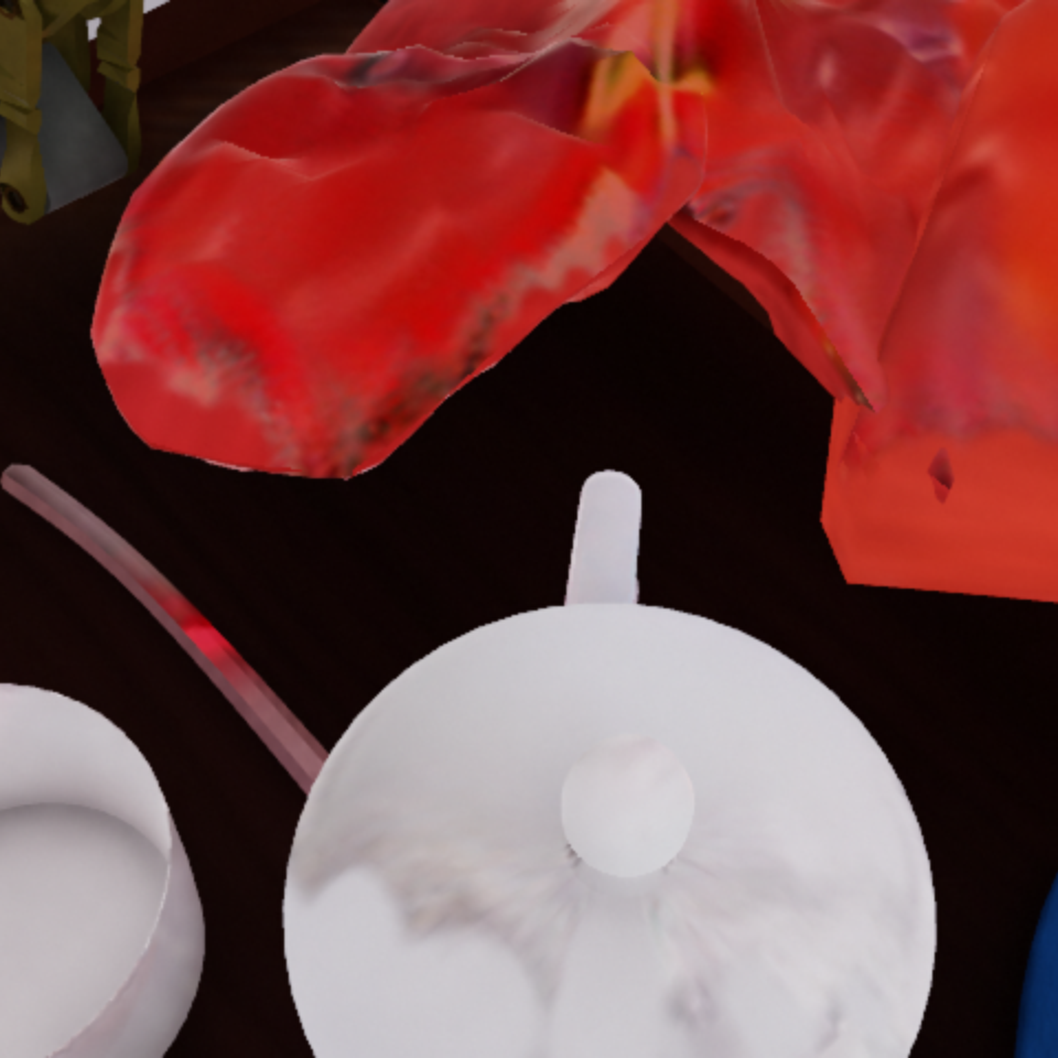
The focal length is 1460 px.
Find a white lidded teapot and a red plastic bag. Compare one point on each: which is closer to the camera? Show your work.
White lidded teapot: pixel (600, 547), depth ~ 24.7 cm
Red plastic bag: pixel (477, 155), depth ~ 30.4 cm
Depths: 24.7 < 30.4
Closer to the camera: white lidded teapot
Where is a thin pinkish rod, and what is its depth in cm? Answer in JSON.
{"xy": [285, 743], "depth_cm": 31.5}
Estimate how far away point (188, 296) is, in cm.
28.1
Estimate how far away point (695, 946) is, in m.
0.19
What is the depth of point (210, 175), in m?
0.30
